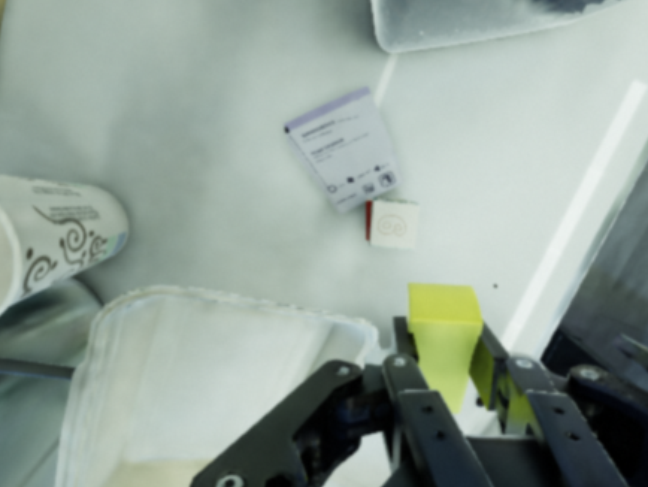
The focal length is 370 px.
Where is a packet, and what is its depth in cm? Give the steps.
Location: (339, 151)
Edge pixels: (307, 171), (386, 132)
Span in pixels = sqrt((386 - 307)^2 + (171 - 132)^2) = 88 px
Physical span: about 6.7 cm
Distance from the camera = focal length * physical span / span in pixels = 370 * 6.7 / 88 = 28.2 cm
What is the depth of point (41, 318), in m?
0.256
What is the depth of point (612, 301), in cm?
122.2
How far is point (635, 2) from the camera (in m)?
0.264
